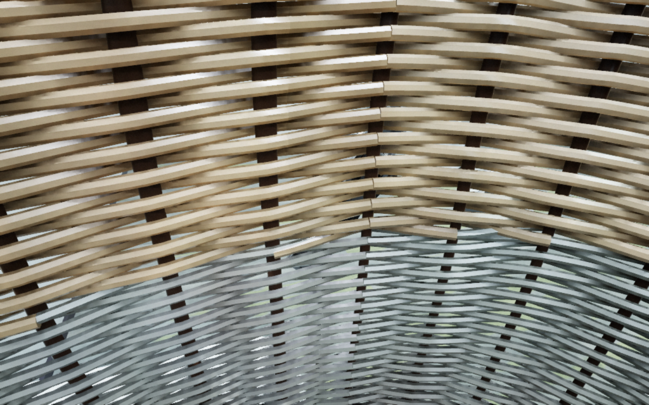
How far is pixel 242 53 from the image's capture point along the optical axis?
0.113 m

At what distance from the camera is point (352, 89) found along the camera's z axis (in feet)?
0.411

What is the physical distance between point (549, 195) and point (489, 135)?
0.034 metres

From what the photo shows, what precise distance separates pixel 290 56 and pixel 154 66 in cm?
4.3

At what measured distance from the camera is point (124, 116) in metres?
0.111

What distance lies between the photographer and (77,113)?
108 millimetres

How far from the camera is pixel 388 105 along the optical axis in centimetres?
13.4

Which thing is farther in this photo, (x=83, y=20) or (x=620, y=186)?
(x=620, y=186)

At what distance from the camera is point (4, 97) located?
0.097 metres

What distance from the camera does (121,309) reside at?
0.141 meters

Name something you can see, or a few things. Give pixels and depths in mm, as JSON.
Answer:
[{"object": "clothes basket", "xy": [559, 65], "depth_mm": 124}]

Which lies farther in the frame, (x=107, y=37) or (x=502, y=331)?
(x=502, y=331)

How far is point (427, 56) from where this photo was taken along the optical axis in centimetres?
12.4

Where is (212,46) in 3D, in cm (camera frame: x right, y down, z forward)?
(-3.5, -4.9, 11.2)

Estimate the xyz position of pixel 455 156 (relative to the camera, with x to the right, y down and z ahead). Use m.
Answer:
(0.050, -0.017, 0.135)

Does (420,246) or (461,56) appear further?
(420,246)

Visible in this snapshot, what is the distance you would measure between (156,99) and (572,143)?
14.9 centimetres

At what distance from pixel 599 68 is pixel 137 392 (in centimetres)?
22.6
